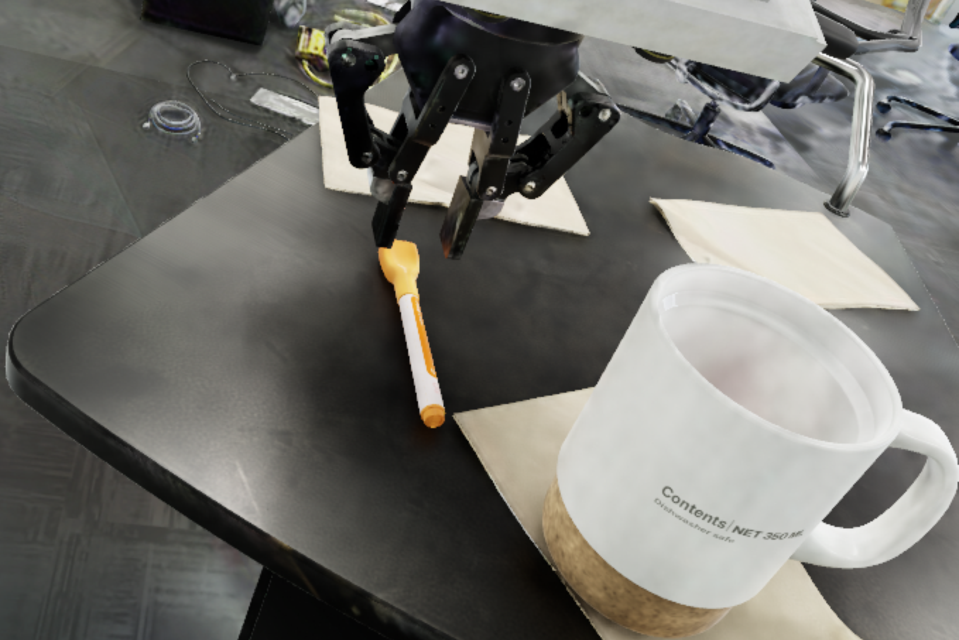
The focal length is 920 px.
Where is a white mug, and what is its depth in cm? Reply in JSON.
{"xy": [728, 360], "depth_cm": 35.5}
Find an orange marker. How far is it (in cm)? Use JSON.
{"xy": [408, 303], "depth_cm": 44.0}
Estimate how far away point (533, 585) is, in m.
0.343
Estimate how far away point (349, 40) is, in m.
0.381
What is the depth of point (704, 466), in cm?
28.4
